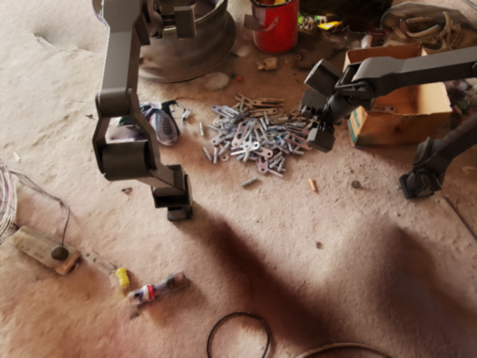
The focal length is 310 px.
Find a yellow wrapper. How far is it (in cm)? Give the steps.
Position in the image: (334, 25)
Edge pixels: (320, 29), (340, 25)
Apparent size = √((340 − 320)² + (29 − 25)²) = 20 px
Physical size ≈ 6.8 cm
Distance = focal length × physical size ÷ apparent size = 310 × 6.8 ÷ 20 = 105.4 cm
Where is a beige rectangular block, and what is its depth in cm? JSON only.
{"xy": [36, 247], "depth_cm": 76.8}
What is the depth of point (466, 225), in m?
0.772
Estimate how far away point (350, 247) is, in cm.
76.1
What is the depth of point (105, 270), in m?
0.761
